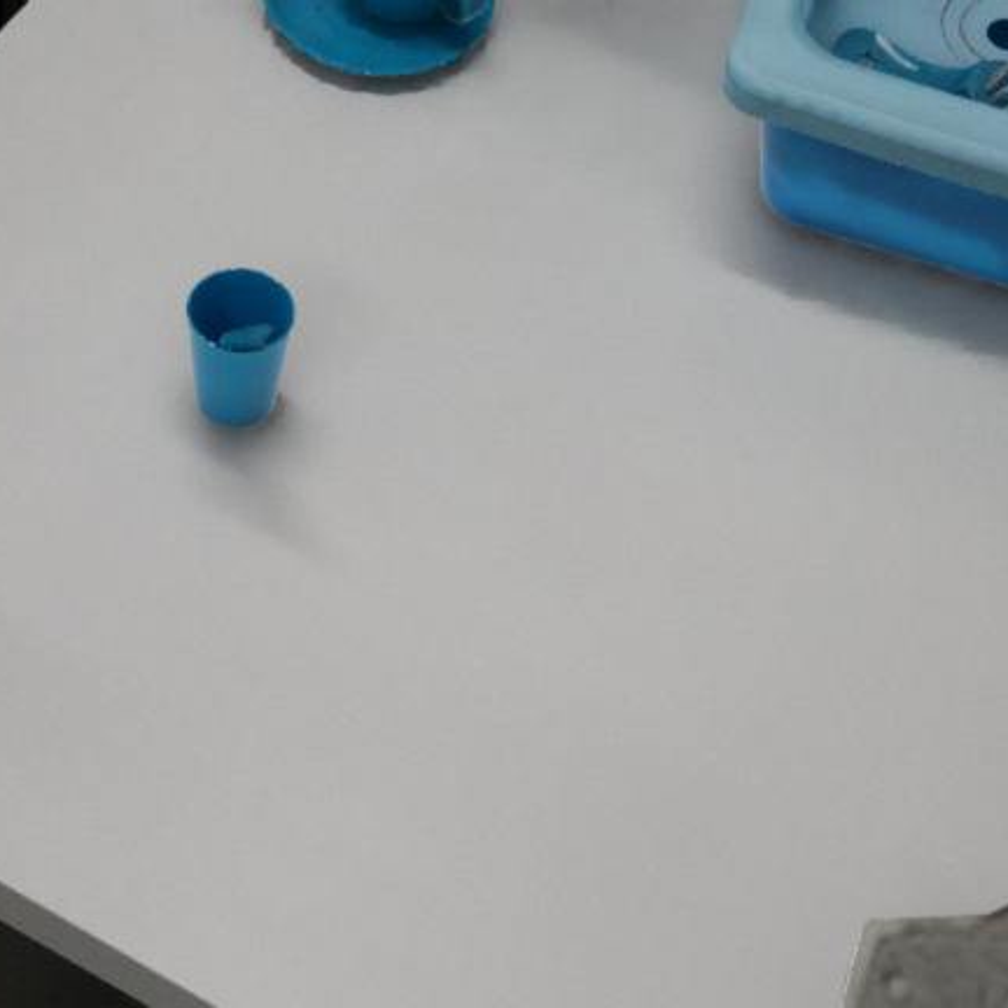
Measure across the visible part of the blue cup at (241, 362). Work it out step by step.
Real span ≈ 6.2 cm
Edge pixels: (241, 268), (241, 427)
Span in the image = 427 - 268 = 159 px
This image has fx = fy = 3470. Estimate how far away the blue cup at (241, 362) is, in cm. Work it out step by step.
Depth = focal length × real span / span in the image = 3470 × 6.2 / 159 = 135.3 cm
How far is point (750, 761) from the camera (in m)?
1.267
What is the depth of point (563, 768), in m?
1.259
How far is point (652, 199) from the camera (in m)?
1.427
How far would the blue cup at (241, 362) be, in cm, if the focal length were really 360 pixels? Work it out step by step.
Depth = focal length × real span / span in the image = 360 × 6.2 / 159 = 14.0 cm
